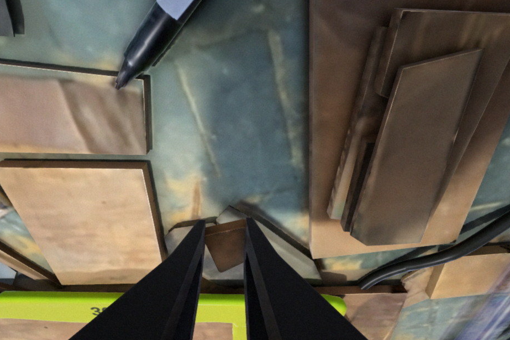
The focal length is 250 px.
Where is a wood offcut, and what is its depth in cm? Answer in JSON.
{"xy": [430, 127], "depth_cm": 10.2}
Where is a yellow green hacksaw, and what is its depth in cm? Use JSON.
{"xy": [48, 306], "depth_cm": 17.3}
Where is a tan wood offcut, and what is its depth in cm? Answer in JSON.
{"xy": [79, 230], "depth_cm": 15.5}
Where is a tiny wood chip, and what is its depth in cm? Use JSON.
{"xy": [230, 240], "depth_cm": 11.2}
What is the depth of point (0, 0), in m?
0.097
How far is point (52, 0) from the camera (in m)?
0.102
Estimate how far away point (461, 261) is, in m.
0.167
